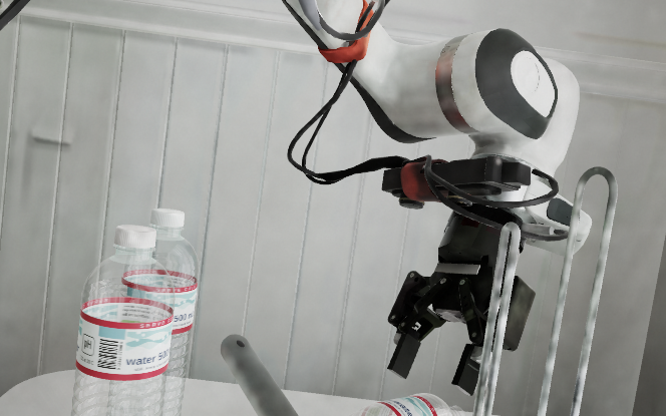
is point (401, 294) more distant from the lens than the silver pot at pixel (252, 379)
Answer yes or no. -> Yes.
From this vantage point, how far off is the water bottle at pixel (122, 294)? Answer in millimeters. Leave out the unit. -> 437
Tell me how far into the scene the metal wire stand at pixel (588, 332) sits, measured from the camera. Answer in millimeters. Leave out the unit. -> 444
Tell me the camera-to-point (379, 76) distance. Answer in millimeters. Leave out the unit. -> 657
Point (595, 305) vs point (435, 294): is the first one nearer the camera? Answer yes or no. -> Yes.
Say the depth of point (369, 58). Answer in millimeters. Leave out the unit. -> 642
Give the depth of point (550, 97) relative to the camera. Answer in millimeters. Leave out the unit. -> 617
